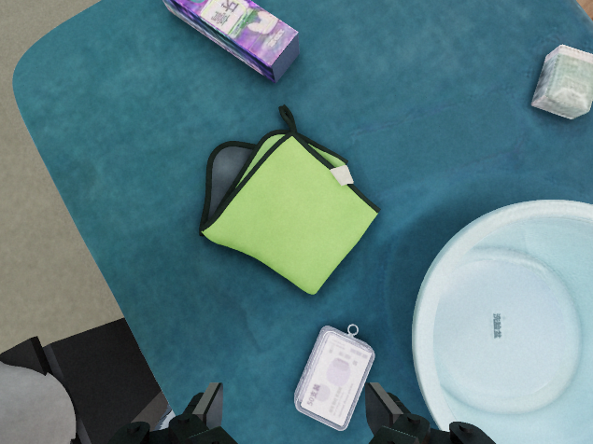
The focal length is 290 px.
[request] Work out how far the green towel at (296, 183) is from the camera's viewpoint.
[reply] around 33.8 centimeters
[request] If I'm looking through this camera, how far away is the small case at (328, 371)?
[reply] around 30.7 centimeters
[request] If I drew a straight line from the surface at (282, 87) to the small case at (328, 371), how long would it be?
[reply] around 34.4 centimeters
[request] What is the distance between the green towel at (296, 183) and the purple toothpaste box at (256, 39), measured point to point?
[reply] around 17.3 centimeters
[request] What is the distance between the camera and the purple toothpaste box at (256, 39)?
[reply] around 33.7 centimeters
